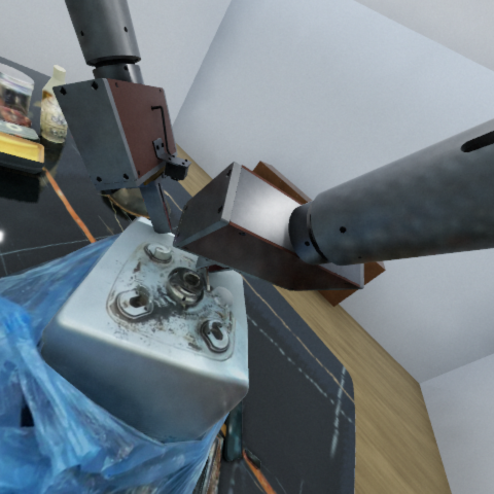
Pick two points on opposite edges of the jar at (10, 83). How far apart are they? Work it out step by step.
Physical span: about 11.3 cm
Edge pixels: (3, 105), (16, 69)
Span in pixels = sqrt((16 - 3)^2 + (105 - 69)^2) = 38 px
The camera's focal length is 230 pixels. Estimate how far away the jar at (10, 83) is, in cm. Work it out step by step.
Distance from the camera = focal length * physical span / span in pixels = 230 * 11.3 / 38 = 68.4 cm
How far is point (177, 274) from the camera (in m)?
0.254
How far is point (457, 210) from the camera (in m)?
0.087
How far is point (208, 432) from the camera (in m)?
0.267
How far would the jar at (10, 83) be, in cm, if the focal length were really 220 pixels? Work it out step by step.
Distance from the camera = focal length * physical span / span in pixels = 220 * 11.3 / 38 = 65.4 cm
